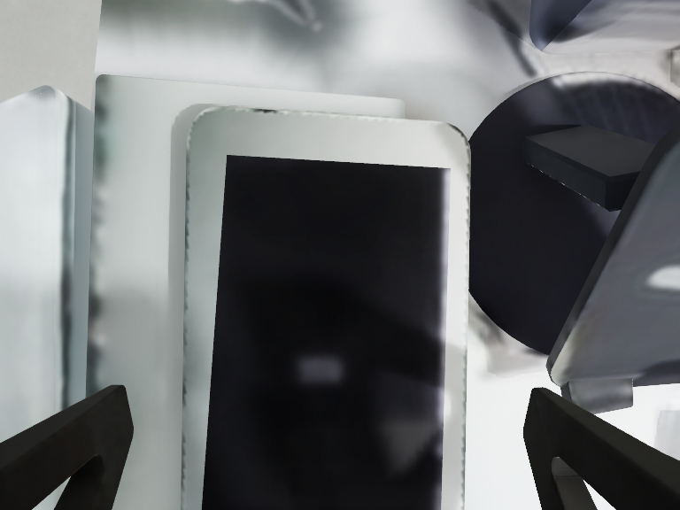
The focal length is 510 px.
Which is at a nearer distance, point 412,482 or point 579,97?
point 412,482

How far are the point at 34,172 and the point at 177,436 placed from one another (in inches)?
3.07

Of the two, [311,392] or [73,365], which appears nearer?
[311,392]

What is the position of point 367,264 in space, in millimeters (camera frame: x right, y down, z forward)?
(7, 2, 122)

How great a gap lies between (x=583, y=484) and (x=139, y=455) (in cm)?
10.4

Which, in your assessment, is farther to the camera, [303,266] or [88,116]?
[88,116]

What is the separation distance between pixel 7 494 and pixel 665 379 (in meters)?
0.15

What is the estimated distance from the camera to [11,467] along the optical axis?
0.241 feet

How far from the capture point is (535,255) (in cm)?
16.0

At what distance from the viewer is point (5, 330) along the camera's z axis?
0.430ft

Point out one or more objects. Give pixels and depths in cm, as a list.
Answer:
- white phone (278,345): 12.2 cm

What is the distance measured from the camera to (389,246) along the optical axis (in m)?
0.12

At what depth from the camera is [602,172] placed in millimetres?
113

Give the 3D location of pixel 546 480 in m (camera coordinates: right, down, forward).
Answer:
(0.042, 0.046, 0.103)

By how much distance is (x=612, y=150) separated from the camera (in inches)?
4.98

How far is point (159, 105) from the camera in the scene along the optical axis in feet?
0.43

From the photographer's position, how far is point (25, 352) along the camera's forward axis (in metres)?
0.13
